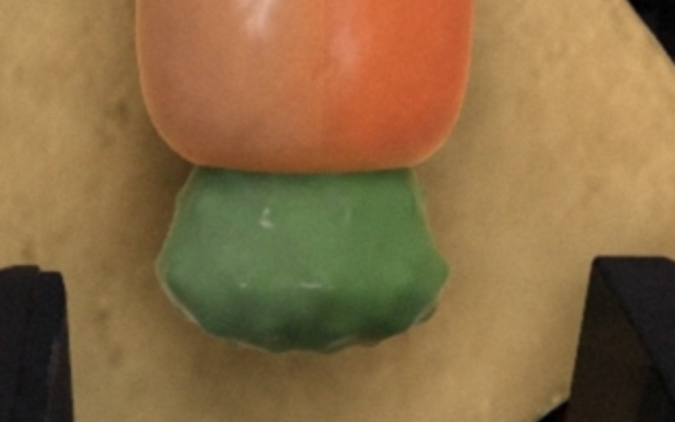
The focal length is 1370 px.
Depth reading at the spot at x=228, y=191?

I'd say 0.146 m.

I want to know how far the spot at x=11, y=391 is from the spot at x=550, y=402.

Around 0.093 m, point to point.

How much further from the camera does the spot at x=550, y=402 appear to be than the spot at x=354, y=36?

It's 0.039 m deeper.

